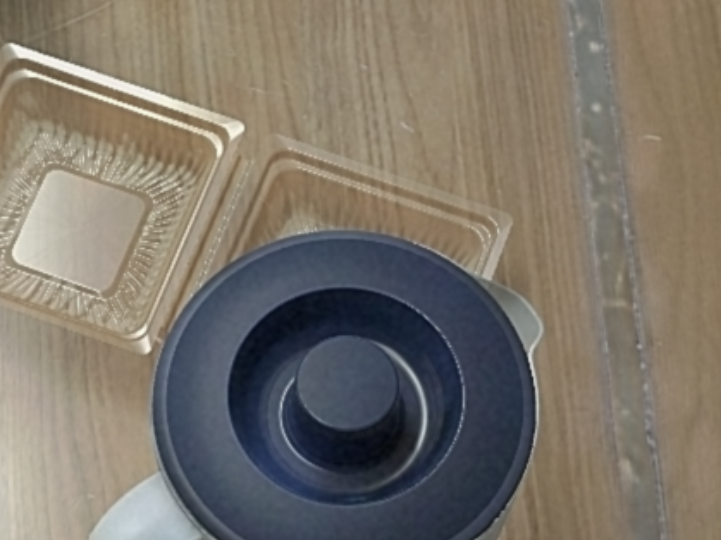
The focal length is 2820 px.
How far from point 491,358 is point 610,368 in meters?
0.303

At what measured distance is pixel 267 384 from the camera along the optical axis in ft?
3.907

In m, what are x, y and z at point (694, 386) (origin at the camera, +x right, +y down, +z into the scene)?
(0.175, 0.061, 1.470)

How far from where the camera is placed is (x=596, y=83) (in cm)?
154.2

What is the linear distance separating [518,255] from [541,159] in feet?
0.194

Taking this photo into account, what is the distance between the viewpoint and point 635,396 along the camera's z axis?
1466 millimetres

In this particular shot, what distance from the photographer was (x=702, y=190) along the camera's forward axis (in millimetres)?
1518

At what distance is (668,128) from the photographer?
153.3cm

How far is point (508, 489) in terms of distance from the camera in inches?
45.64

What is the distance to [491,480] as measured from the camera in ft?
3.798

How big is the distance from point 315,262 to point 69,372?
0.302 m

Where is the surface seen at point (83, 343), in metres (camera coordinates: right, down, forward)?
(-0.144, 0.038, 1.466)

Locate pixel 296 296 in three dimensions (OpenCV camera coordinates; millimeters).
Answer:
(-27, 11, 1184)

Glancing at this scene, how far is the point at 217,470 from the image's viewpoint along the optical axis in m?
1.152

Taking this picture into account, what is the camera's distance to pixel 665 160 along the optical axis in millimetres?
1524
